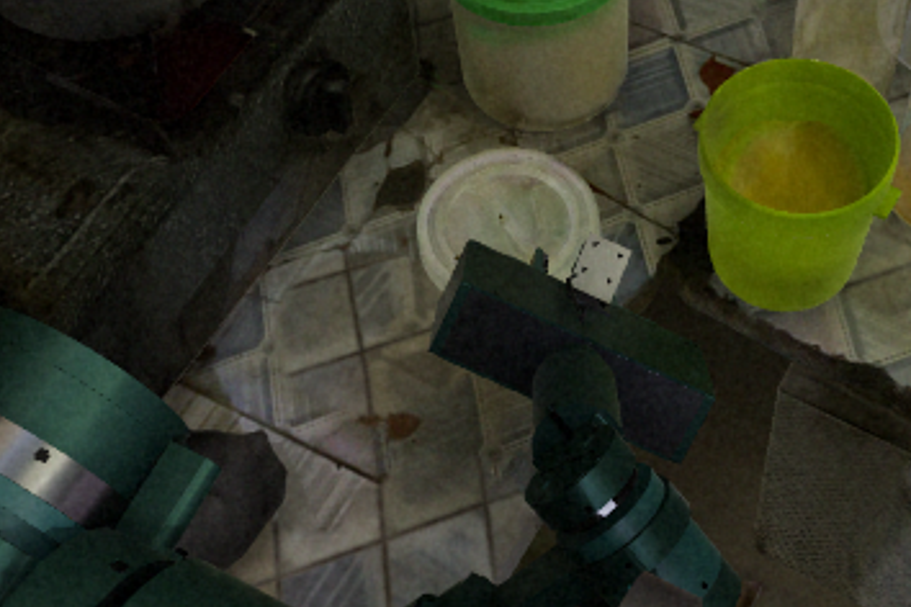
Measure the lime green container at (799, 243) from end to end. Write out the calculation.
Actual span ≈ 16.2 cm
Edges: (787, 59), (818, 303)
Apparent span = √((818 - 787)² + (303 - 59)²) = 246 px
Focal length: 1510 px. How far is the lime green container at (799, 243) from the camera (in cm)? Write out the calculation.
Distance from the camera = focal length × actual span / apparent span = 1510 × 16.2 / 246 = 99.4 cm
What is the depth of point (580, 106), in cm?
108.6
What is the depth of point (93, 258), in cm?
84.6
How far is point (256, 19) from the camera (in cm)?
103.5
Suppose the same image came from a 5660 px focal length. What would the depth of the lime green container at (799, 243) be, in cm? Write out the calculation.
Distance from the camera = focal length × actual span / apparent span = 5660 × 16.2 / 246 = 372.7 cm
